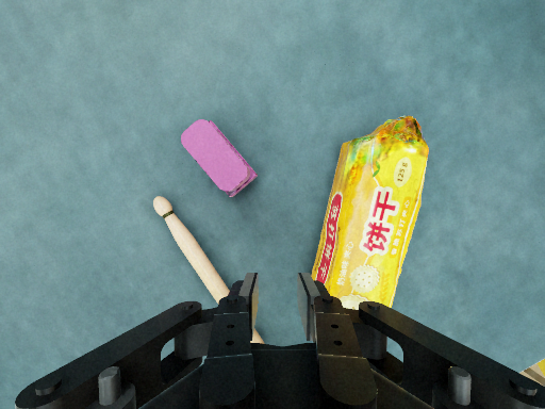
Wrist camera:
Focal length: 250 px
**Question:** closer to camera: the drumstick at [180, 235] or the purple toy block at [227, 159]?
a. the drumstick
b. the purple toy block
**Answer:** b

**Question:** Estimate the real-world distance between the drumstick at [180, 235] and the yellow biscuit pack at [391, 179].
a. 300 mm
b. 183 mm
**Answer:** b

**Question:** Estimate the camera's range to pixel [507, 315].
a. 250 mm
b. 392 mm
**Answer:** a

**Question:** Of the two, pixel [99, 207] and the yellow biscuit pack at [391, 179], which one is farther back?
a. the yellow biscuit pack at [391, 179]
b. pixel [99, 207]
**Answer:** b

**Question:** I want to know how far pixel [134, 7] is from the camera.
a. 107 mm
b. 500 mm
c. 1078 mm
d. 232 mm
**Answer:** d

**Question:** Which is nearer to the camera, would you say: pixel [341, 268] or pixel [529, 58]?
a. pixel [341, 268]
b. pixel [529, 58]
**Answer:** a

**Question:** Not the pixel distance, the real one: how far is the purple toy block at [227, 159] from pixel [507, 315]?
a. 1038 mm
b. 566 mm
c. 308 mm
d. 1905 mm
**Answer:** c

